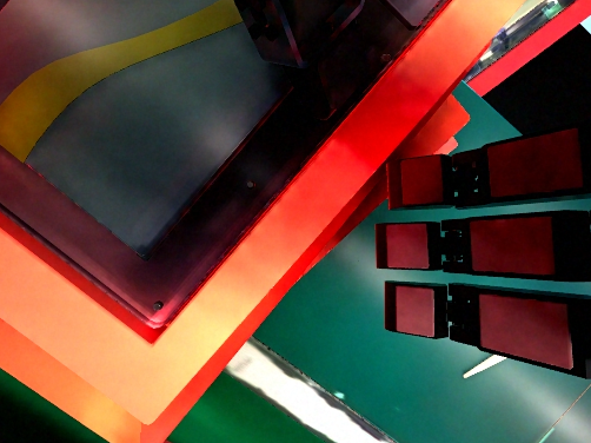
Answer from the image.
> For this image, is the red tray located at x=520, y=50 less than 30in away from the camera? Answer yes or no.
yes
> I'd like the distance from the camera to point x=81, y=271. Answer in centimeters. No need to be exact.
roughly 13cm
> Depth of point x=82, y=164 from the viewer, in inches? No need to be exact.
roughly 5in
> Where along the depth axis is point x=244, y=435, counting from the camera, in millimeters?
roughly 287mm
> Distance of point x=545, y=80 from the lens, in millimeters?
roughly 596mm
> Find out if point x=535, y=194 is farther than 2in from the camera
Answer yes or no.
yes
